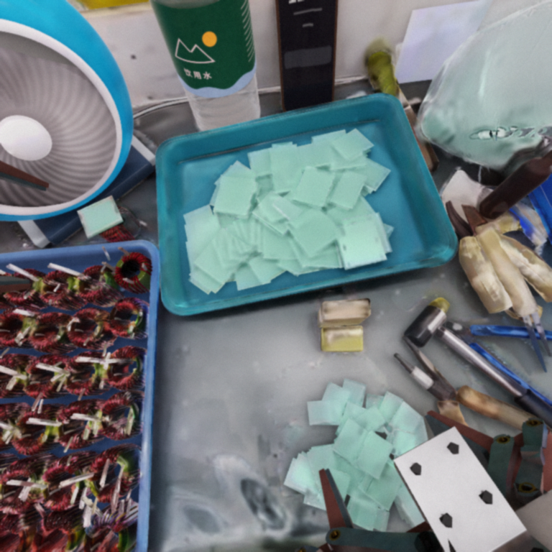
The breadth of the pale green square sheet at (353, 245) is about 1.9 inches.
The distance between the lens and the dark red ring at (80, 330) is 13.2 inches.
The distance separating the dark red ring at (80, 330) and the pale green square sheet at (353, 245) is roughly 12.7 inches.
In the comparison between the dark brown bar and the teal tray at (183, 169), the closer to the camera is the dark brown bar.
